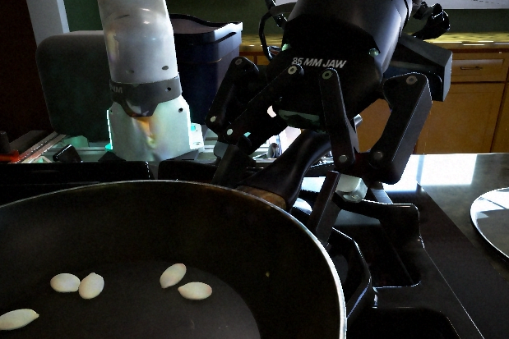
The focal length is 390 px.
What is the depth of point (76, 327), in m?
0.18
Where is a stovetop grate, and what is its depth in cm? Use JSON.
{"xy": [398, 220], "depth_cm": 29.4}
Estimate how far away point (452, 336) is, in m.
0.22
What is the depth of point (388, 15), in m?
0.24
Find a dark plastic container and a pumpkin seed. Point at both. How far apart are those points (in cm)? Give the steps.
Dark plastic container: pixel (203, 34), depth ≈ 78.0 cm
Pumpkin seed: pixel (201, 291), depth ≈ 19.7 cm
Difference across the image ≈ 33.8 cm
Depth difference = 78.0 - 19.7 = 58.3 cm
Distance = √(difference across the image² + depth difference²) = √(33.8² + 58.3²) = 67.4 cm
